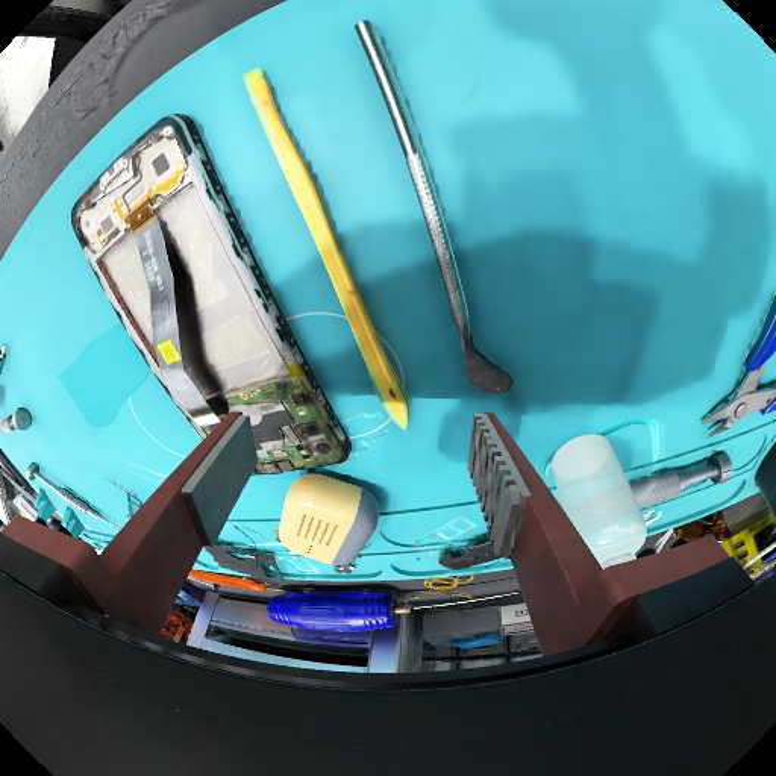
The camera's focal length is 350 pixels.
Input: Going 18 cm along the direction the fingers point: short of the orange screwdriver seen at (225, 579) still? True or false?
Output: false
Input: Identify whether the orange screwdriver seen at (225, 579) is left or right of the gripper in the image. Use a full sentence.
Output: The orange screwdriver seen at (225, 579) lies to the gripper's left.
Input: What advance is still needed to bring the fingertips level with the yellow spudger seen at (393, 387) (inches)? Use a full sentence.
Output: The forward offset of the yellow spudger seen at (393, 387) from the gripper's fingertips along the tool axis is 1 in.
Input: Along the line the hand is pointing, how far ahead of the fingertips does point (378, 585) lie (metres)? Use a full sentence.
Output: The approach-axis offset between the TCP and point (378, 585) is 0.09 m.
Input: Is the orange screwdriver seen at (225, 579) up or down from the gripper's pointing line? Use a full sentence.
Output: For pointing at the orange screwdriver seen at (225, 579), the required vertical shift in the gripper frame is down.
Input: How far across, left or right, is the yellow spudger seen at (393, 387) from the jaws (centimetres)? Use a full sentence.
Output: With respect to the gripper tips, the lateral displacement of the yellow spudger seen at (393, 387) is 1 cm right.
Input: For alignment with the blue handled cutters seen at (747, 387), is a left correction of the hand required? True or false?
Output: false
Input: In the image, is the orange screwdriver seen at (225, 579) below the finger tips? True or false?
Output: True.
